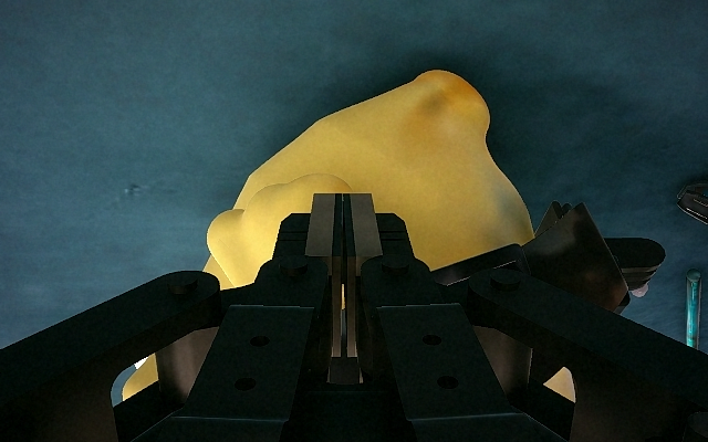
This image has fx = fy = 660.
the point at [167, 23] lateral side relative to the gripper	Left.
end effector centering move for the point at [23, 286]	Left: 0.167 m and down: 0.102 m.
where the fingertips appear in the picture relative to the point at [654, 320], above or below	Above.
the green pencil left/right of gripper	Right.
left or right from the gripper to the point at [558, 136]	Right.
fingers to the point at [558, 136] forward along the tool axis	0.109 m.
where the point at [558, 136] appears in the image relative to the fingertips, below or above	Above.
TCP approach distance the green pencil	0.188 m.
